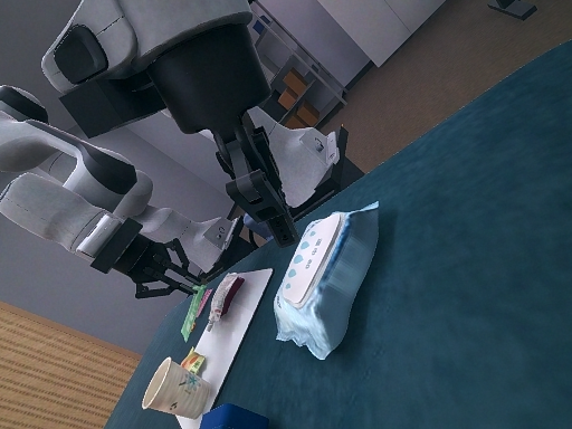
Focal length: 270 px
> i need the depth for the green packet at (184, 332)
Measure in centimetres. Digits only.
52.6
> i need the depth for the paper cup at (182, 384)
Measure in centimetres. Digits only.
42.4
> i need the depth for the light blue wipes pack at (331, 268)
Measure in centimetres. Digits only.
29.4
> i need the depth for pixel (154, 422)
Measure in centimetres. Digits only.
57.7
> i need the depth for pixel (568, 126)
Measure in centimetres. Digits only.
22.9
